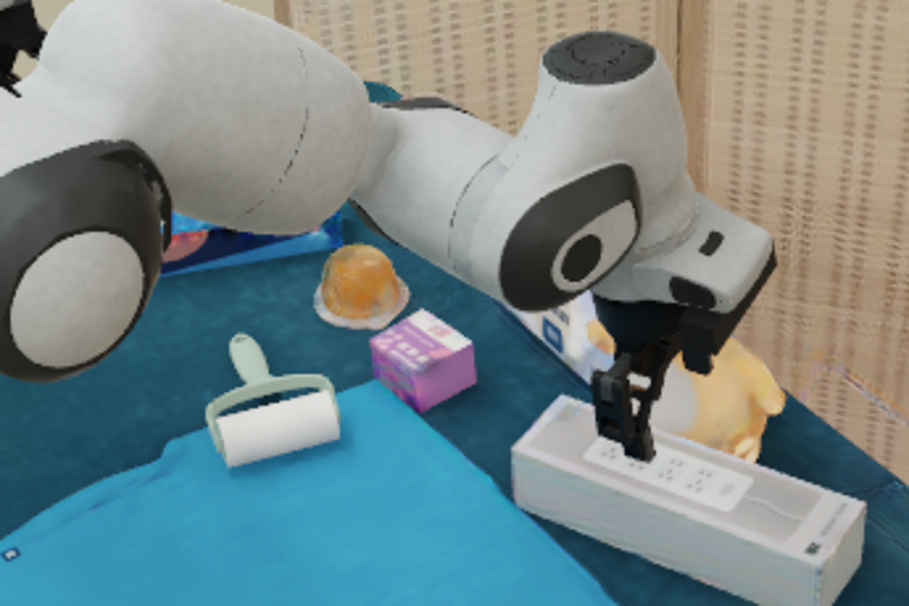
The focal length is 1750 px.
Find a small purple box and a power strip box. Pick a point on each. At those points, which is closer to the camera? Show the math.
Small purple box: pixel (414, 349), depth ~ 154.0 cm
Power strip box: pixel (720, 517), depth ~ 131.0 cm
Comparison: 131.0 < 154.0
Closer: power strip box
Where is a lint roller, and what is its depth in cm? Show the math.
Pixel: (272, 430)
Edge pixels: (208, 407), (326, 378)
Size in pixels = sqrt((326 - 208)**2 + (407 - 378)**2) = 122 px
True size ~ 10.6 cm
Depth = focal length * true size / size in pixels = 1750 * 10.6 / 122 = 152.0 cm
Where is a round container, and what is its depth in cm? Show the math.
Pixel: (349, 270)
Edge pixels: (318, 287), (405, 287)
Size in pixels = 405 - 318 = 87 px
True size ~ 8.5 cm
Depth = focal length * true size / size in pixels = 1750 * 8.5 / 87 = 171.0 cm
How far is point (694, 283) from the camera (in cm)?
113.2
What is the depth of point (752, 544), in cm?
128.9
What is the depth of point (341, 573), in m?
1.39
